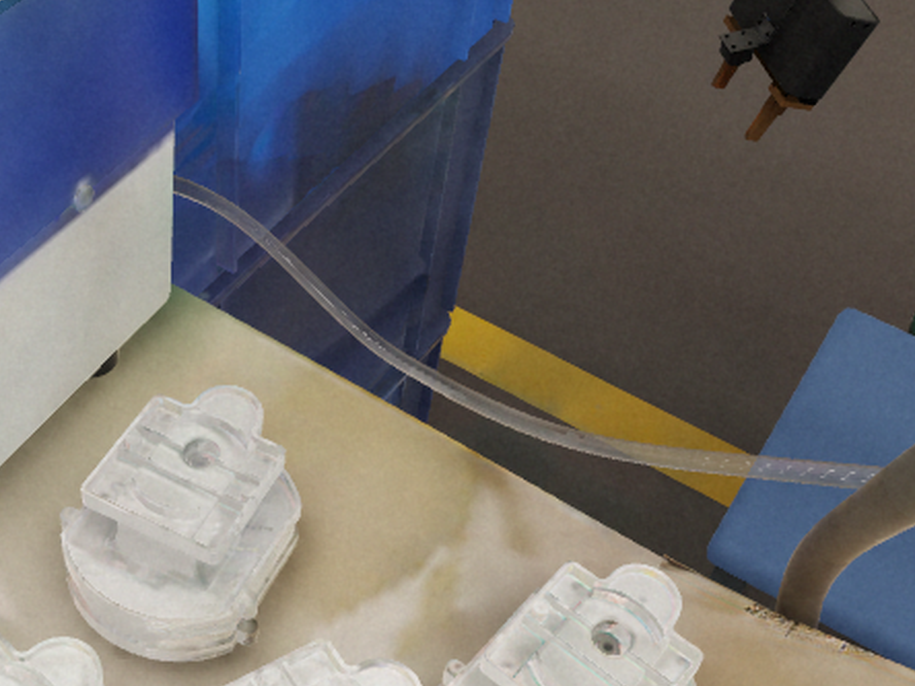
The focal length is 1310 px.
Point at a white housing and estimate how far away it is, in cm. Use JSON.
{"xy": [215, 538], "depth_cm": 36.7}
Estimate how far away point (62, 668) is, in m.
0.335
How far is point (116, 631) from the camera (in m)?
0.382
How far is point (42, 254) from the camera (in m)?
0.377
